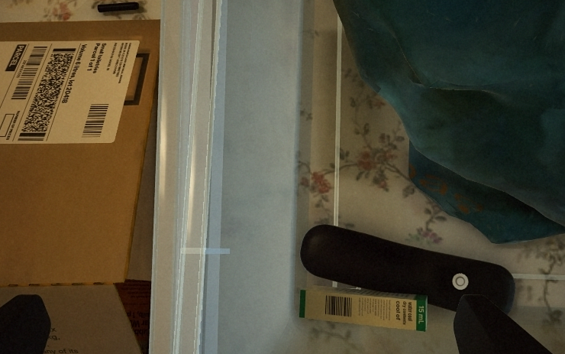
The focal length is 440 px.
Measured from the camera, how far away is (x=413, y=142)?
0.29m

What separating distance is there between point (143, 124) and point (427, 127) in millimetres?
191

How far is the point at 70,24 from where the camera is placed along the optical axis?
0.37m

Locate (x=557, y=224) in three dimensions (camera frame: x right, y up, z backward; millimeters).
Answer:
(222, -38, -356)

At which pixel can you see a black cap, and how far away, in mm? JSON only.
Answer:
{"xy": [124, 8], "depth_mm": 464}

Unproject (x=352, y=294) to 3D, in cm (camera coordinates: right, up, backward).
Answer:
(5.8, -9.7, -36.5)

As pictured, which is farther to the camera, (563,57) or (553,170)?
(553,170)

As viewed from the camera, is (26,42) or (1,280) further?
(26,42)

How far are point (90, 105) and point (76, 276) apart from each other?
12.9cm

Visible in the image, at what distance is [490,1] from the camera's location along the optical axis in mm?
181

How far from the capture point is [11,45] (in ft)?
1.17

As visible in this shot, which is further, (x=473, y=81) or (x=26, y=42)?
(x=26, y=42)

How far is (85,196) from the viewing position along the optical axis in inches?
11.13

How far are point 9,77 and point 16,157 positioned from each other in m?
0.08

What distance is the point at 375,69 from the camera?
0.26 m

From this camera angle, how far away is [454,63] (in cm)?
19.1

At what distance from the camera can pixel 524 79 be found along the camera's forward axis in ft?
0.56

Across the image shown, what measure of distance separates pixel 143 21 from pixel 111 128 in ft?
0.38

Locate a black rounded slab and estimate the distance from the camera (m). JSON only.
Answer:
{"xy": [336, 250], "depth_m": 0.399}
